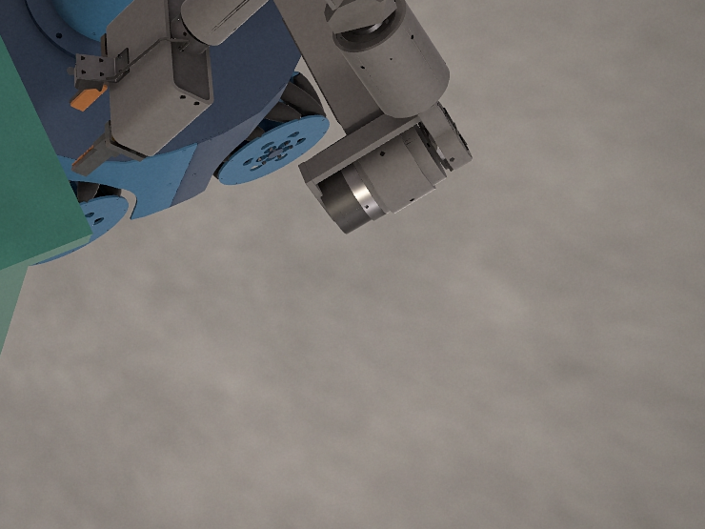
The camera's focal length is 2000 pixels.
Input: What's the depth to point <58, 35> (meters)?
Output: 2.72 metres
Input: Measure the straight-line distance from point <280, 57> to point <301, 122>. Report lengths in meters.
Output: 0.11 metres
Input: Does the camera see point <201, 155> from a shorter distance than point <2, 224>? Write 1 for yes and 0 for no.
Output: 0
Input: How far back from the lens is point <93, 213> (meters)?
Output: 2.78 metres
